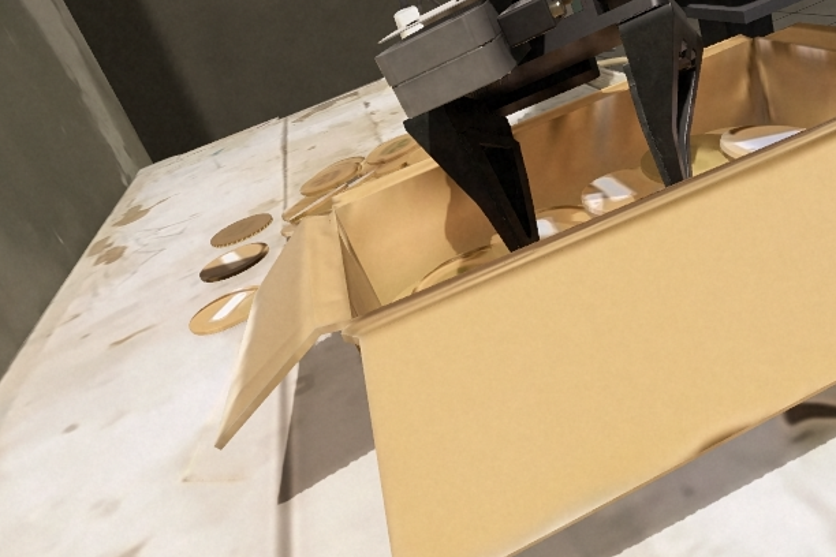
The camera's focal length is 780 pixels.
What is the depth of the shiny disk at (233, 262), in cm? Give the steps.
Actual size ≈ 5.5 cm
Endpoints: (199, 277), (268, 247)
Size in pixels = √((268 - 199)² + (277 - 247)²) = 75 px
Depth = focal length · actual size / size in pixels = 780 · 5.5 / 75 = 57.2 cm
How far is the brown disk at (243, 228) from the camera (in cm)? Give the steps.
Actual size ≈ 5.4 cm
Endpoints: (212, 245), (271, 215)
Size in pixels = √((271 - 212)² + (245 - 215)²) = 66 px
Depth = focal length · actual size / size in pixels = 780 · 5.4 / 66 = 63.8 cm
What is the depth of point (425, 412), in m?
0.225
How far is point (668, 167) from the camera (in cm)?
30.2
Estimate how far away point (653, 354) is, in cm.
22.6
